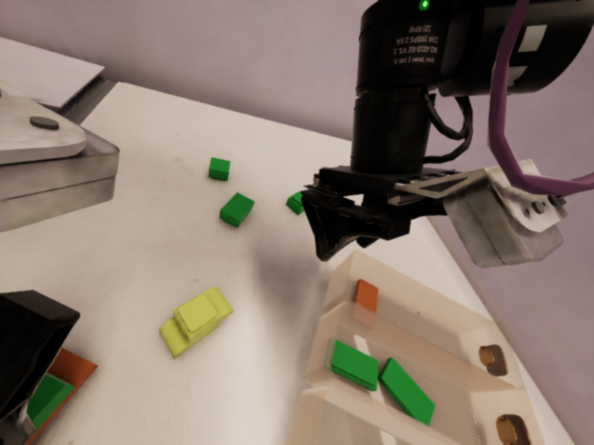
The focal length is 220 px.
which nearer the surface at column 370, row 187 vs the translucent container at column 427, row 306: surface at column 370, row 187
est. distance the surface at column 481, row 132 to the yellow green toy brick at column 211, row 300 (cm): 59.6
the surface at column 134, row 55 depth estimate (cm): 47.5
distance camera to the yellow green toy brick at column 211, row 300 (cm): 22.3
the surface at column 231, row 324 observed depth (cm): 25.0
